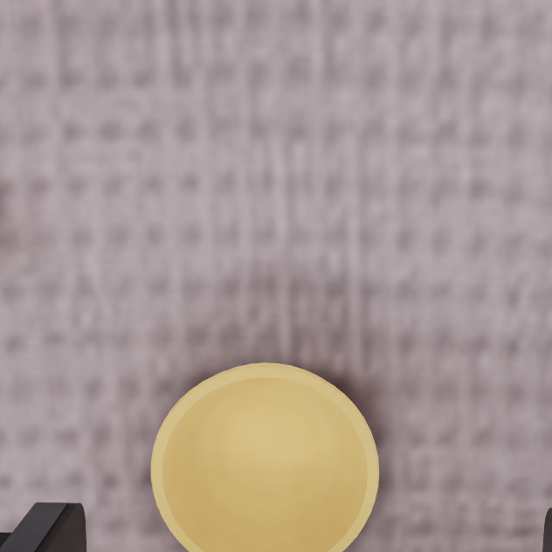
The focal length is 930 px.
How far back from the lens is the yellow bowl at (284, 500)? (Unit: centimetres)
I'd say 21.6 cm.

The surface at (283, 483) further away than the surface at (37, 510)?
yes

What depth would a depth sensor at the camera report for the surface at (251, 427)? (Unit: centimetres)
Maybe 21.4 cm.

Check whether the distance from the camera to the surface at (229, 490) exceeds 10 cm.
yes

What's the distance between the yellow bowl at (284, 500) and the surface at (283, 483)? (Unit: centimetres)
Approximately 0.4 cm.

I want to know how far the surface at (327, 527) is from the camera. (Unit: centimetres)
20.7 cm from the camera.

Estimate the real-world distance between the surface at (327, 527) and the surface at (325, 469). (Unit: centimetres)
I'd say 1.4 cm.

how far past the surface at (74, 545) is the surface at (325, 469), depth-wise
(Unit: centimetres)
The gap is 7.3 cm.

